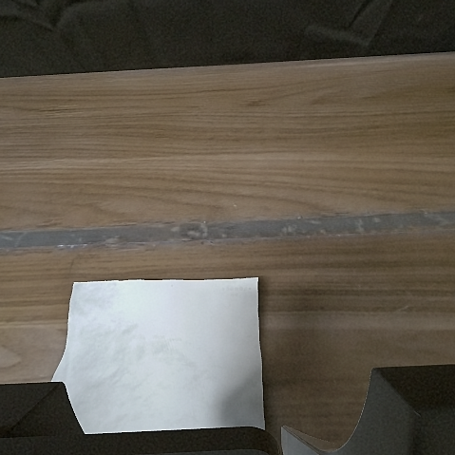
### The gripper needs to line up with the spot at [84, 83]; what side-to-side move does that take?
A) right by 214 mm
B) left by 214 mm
B

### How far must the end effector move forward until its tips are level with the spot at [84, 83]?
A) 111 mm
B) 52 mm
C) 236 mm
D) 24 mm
C

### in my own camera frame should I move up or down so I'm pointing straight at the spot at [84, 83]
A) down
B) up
B

